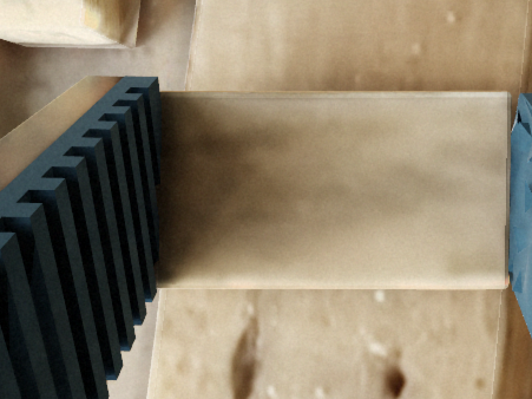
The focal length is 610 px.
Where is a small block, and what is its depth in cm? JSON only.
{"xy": [418, 178], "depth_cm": 7.3}
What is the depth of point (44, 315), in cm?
4.7
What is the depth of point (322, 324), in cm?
9.5
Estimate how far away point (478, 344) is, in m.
0.095
